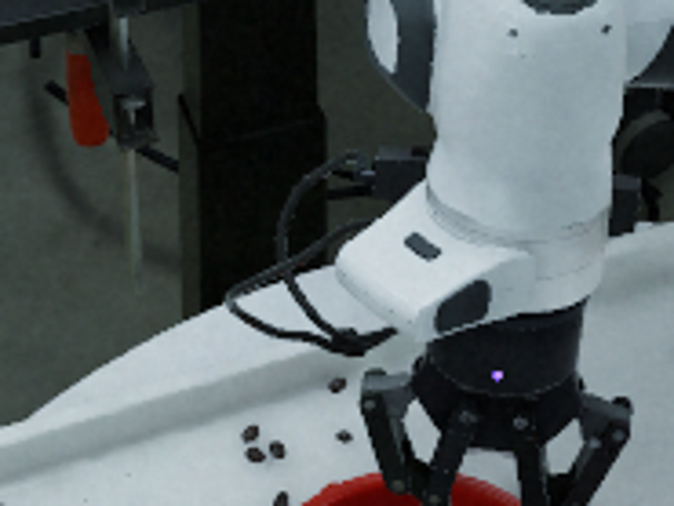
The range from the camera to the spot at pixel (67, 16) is 2.89 m.
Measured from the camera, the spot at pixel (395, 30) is 2.53 m away.
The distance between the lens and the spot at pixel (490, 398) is 2.60 m.
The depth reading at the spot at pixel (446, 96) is 2.49 m.
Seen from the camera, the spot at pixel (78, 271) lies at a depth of 3.91 m.
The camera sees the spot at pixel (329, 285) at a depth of 2.93 m.
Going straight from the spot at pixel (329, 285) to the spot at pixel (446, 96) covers 0.45 m.
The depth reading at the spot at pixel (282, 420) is 2.86 m.
